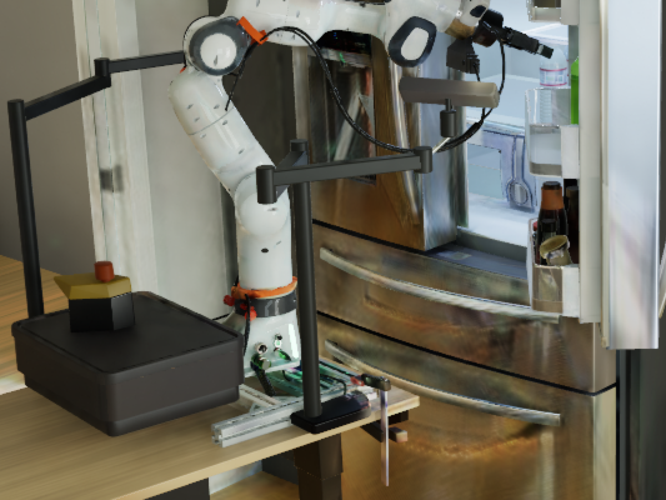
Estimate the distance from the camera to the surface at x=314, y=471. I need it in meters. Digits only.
3.77
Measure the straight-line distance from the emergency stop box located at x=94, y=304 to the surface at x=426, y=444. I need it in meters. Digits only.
1.04
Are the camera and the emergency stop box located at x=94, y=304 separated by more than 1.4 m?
Yes
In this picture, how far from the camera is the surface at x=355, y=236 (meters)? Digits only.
4.18
